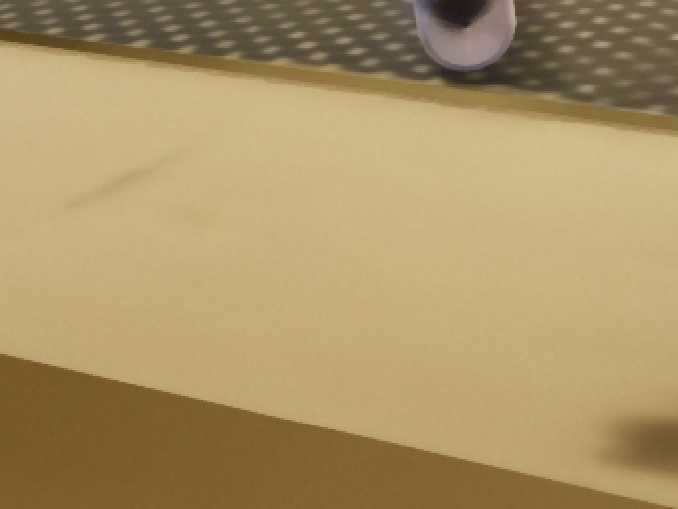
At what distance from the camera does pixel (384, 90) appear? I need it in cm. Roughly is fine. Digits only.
22

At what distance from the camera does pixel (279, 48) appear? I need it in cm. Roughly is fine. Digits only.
23

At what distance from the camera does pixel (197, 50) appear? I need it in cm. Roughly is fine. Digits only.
23

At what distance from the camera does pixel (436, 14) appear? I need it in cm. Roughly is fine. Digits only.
21

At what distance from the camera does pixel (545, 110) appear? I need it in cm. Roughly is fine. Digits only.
21

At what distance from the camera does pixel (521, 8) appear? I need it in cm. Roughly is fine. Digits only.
25

